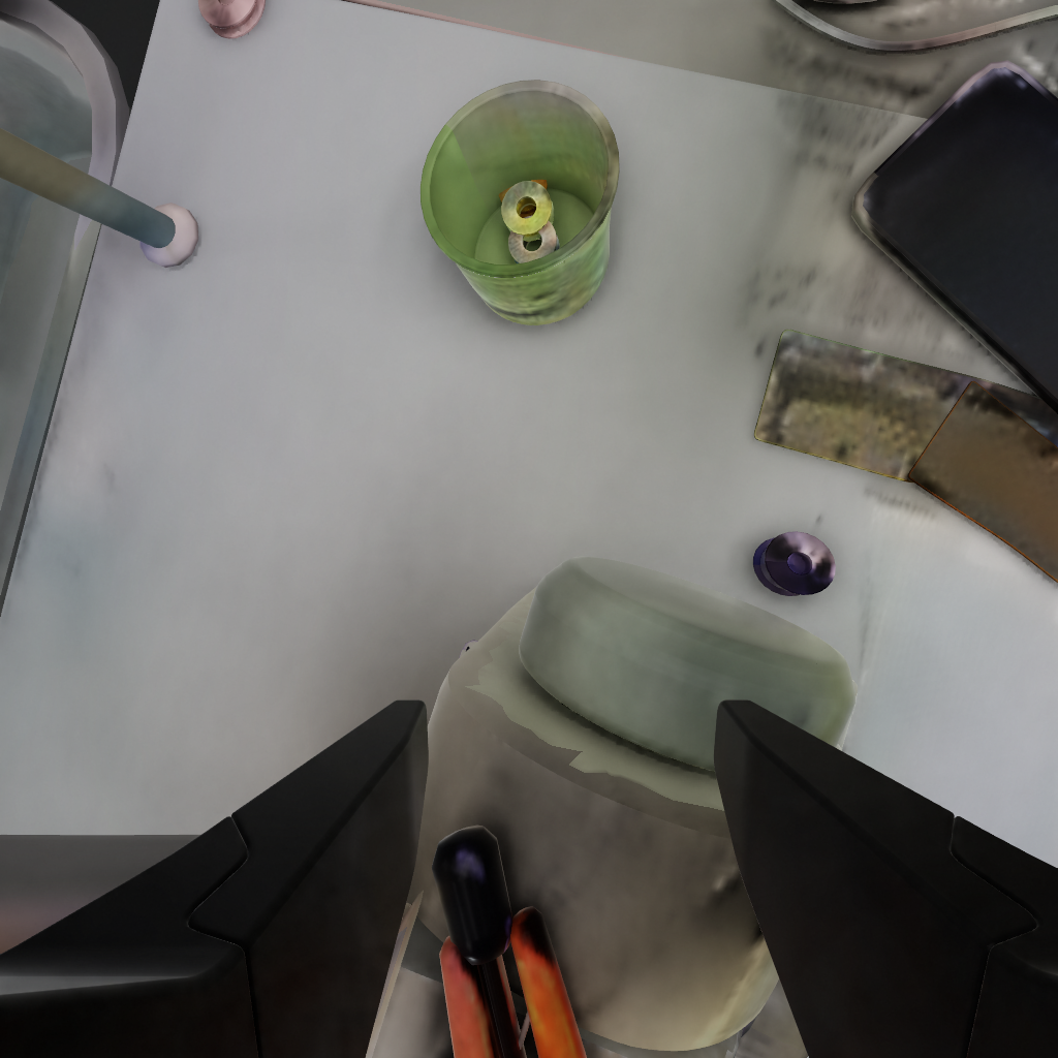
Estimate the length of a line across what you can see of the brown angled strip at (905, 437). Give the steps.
Real span ≈ 5.0 cm
Edges: (895, 479), (925, 364)
Apparent span = √((925 − 895)² + (479 − 364)²) = 119 px
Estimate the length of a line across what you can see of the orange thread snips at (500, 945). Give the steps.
Real span ≈ 2.0 cm
Edges: (439, 954), (550, 938)
Apparent span = √((550 − 439)² + (954 − 938)²) = 112 px
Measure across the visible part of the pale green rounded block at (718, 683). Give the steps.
Real span ≈ 7.3 cm
Edges: (527, 615), (844, 728)
Apparent span = √((844 − 527)² + (728 − 615)²) = 337 px
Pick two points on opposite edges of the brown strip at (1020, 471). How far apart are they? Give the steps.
Real span ≈ 4.4 cm
Edges: (982, 526), (1045, 437)
Apparent span = √((1045 − 982)² + (526 − 437)²) = 109 px
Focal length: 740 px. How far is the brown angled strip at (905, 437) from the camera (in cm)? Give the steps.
Distance from the camera = focal length × real span ÷ apparent span = 740 × 5.0 ÷ 119 = 31.1 cm
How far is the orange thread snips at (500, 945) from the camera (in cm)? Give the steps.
Distance from the camera = focal length × real span ÷ apparent span = 740 × 2.0 ÷ 112 = 13.2 cm
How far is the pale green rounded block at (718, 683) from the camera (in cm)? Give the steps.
Distance from the camera = focal length × real span ÷ apparent span = 740 × 7.3 ÷ 337 = 16.0 cm
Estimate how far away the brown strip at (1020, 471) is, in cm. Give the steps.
Distance from the camera = focal length × real span ÷ apparent span = 740 × 4.4 ÷ 109 = 29.9 cm
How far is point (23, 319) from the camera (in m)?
0.62
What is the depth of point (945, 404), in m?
0.31
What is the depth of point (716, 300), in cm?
33.3
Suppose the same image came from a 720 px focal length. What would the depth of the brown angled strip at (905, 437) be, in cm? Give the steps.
Distance from the camera = focal length × real span ÷ apparent span = 720 × 5.0 ÷ 119 = 30.3 cm
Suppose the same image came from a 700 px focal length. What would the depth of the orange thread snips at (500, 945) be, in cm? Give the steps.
Distance from the camera = focal length × real span ÷ apparent span = 700 × 2.0 ÷ 112 = 12.5 cm
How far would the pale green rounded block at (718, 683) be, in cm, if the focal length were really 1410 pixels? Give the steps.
Distance from the camera = focal length × real span ÷ apparent span = 1410 × 7.3 ÷ 337 = 30.5 cm
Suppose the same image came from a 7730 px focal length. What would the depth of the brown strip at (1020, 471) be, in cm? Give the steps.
Distance from the camera = focal length × real span ÷ apparent span = 7730 × 4.4 ÷ 109 = 312.0 cm
